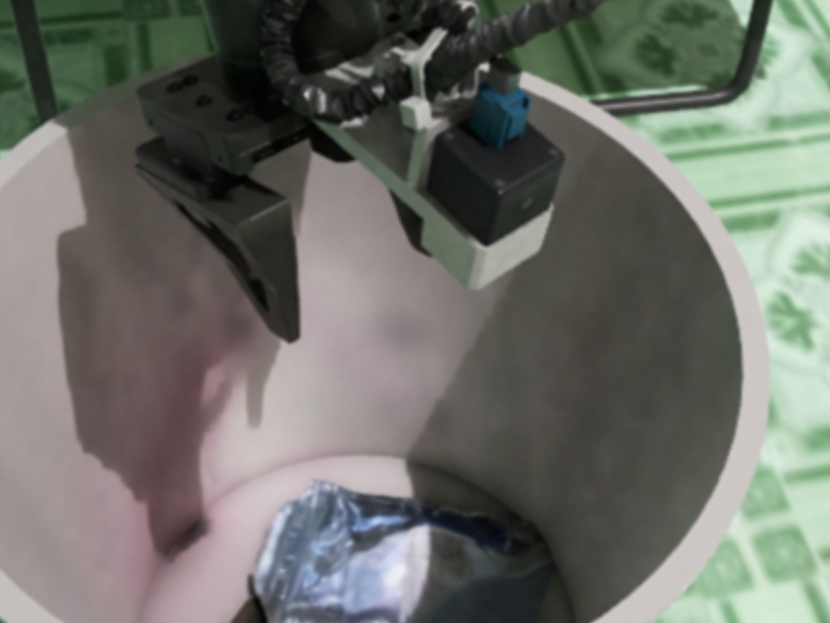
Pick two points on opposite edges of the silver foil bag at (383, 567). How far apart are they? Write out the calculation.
Physical size ≈ 16.8 cm
Edges: (269, 529), (535, 618)
Size in the image = √((535 - 269)² + (618 - 529)²) = 280 px
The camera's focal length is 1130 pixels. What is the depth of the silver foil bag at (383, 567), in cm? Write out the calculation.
Distance from the camera = focal length · physical size / size in the image = 1130 · 16.8 / 280 = 67.8 cm
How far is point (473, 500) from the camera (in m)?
0.708
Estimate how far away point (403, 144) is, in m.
0.353
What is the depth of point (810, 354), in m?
0.819
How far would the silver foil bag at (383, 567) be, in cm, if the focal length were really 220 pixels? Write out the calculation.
Distance from the camera = focal length · physical size / size in the image = 220 · 16.8 / 280 = 13.2 cm
